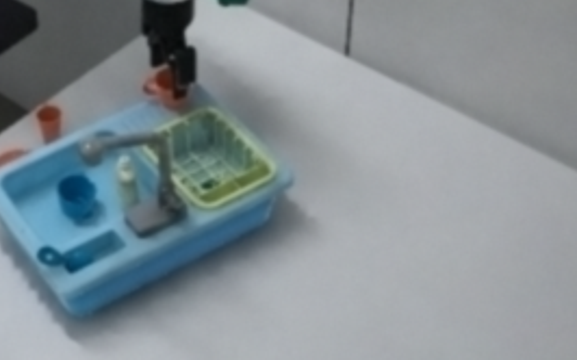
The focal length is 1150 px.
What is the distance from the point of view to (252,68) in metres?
1.988

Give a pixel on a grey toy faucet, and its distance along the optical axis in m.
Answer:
(157, 215), 1.576 m

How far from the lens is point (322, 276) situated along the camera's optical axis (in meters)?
1.661

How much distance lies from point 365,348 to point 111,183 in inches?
17.95

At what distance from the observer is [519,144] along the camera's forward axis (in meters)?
1.876

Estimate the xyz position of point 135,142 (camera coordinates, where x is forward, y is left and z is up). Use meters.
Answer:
(1.458, 0.194, 0.049)

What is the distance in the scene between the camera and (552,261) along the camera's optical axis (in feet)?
5.584

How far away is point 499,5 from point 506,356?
524 millimetres

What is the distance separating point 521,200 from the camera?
5.863 ft

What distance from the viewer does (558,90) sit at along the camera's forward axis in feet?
5.829

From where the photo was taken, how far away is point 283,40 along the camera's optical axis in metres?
2.046

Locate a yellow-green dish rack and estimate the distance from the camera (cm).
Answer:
[241,185], 166.5 cm

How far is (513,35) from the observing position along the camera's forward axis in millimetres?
1773

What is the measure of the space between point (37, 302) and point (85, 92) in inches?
18.16

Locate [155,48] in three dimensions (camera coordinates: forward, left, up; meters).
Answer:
(1.736, 0.201, 0.198)
